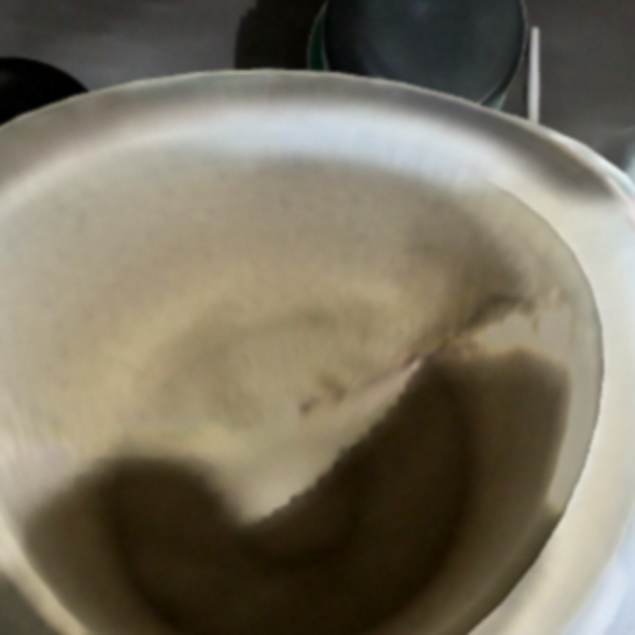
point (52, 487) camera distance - 3.3 in.
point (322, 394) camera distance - 3.8 in.
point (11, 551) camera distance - 2.7 in.
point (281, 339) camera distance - 3.7 in.
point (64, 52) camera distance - 9.4 in.
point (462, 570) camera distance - 3.4 in.
